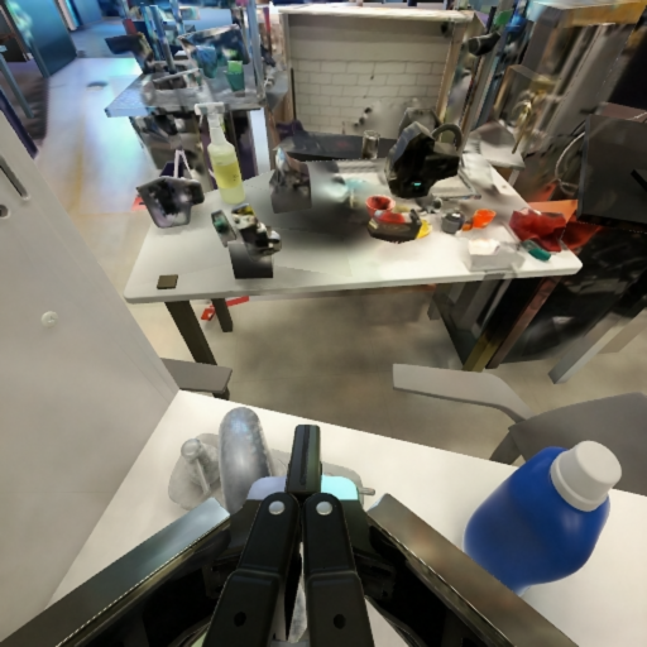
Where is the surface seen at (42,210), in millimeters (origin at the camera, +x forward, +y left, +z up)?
(173, 150, 60)

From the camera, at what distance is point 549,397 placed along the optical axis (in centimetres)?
130.0

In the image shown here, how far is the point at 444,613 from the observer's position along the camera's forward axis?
2.88 inches

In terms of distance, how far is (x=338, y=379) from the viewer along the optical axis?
133.9cm

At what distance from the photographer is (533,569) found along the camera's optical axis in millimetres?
181

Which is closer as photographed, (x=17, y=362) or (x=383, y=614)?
(x=383, y=614)

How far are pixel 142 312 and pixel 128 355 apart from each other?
1.498m

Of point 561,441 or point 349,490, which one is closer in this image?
point 349,490

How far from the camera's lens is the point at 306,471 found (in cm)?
10.8

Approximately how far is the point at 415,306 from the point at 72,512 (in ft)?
5.051

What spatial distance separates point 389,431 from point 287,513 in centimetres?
119.3

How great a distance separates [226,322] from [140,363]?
1.210 metres

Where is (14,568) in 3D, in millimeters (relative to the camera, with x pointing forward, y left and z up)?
(194, 185, -147)

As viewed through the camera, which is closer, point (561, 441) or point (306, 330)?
point (561, 441)

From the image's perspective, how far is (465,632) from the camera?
6.9 cm

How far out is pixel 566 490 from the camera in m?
0.169

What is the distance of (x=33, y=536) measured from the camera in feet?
0.664
